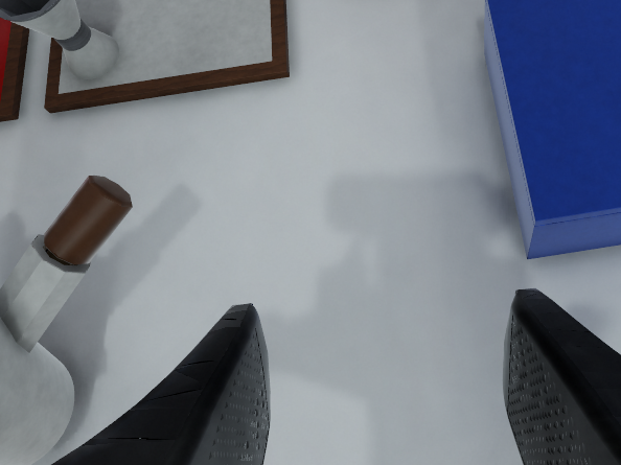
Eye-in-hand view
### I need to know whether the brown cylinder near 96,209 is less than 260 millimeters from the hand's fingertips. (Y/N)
Y.

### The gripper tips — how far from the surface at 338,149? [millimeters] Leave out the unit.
238

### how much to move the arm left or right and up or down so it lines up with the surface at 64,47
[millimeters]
left 164 and up 6

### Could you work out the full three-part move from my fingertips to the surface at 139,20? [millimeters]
left 132, up 16 and forward 307

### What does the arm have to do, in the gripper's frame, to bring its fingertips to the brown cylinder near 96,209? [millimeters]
left 103, down 28 and forward 130

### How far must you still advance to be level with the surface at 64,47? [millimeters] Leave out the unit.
275

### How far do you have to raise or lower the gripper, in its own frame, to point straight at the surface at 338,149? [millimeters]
down 41

